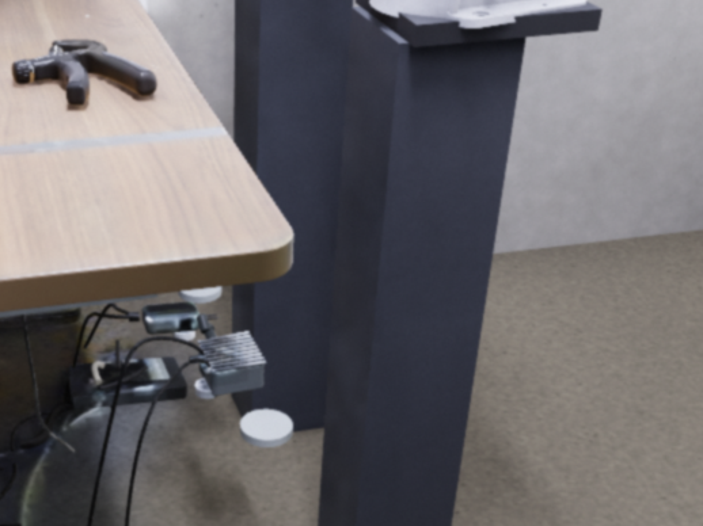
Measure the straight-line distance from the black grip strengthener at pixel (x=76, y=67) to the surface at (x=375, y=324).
Just about 0.50 m.
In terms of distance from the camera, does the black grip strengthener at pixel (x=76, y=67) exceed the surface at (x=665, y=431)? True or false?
False.
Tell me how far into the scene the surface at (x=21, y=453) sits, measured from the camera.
The depth is 1.90 m.
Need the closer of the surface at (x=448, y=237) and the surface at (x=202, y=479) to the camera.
The surface at (x=448, y=237) is in front.
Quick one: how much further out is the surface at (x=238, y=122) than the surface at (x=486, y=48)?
By about 0.61 m.
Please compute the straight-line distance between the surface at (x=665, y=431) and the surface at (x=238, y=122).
approx 0.96 m
